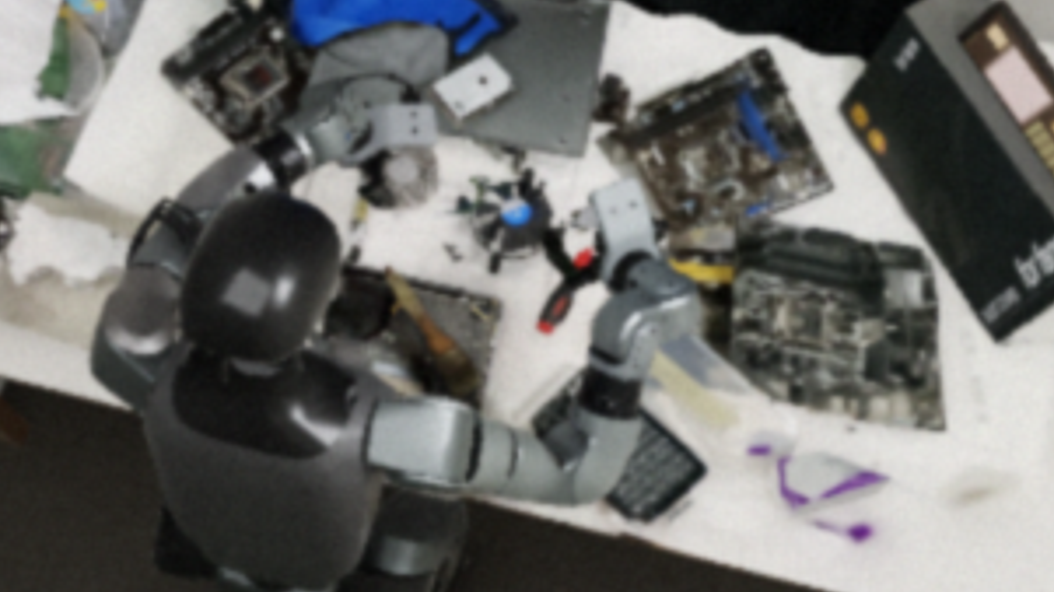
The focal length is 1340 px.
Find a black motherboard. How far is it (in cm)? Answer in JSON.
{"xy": [698, 152], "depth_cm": 159.1}
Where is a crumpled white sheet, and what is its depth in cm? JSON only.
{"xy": [85, 246], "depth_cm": 150.7}
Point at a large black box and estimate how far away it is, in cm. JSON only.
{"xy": [985, 229], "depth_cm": 144.1}
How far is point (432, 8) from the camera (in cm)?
162.6
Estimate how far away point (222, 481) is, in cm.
115.8
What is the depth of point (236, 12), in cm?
166.2
